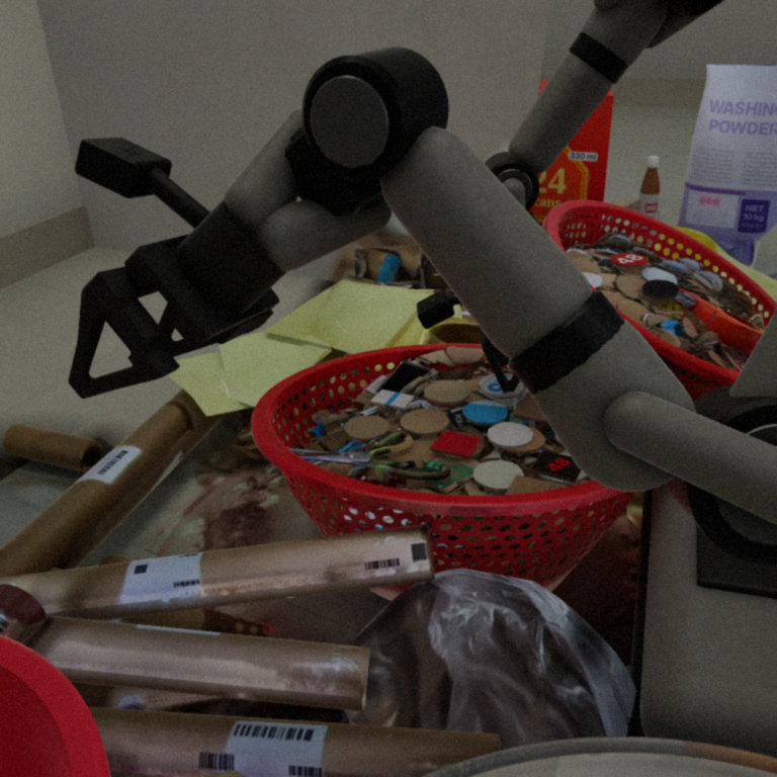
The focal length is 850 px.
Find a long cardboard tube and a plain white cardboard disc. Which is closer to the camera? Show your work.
Long cardboard tube: at (403, 553), depth ≈ 77.0 cm
Plain white cardboard disc: at (502, 437), depth ≈ 100.6 cm
Depths: 77.0 < 100.6
Closer to the camera: long cardboard tube
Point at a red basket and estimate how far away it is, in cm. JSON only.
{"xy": [718, 261], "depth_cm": 145.6}
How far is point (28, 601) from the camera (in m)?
0.739
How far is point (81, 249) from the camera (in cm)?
217.2
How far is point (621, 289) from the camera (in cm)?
126.5
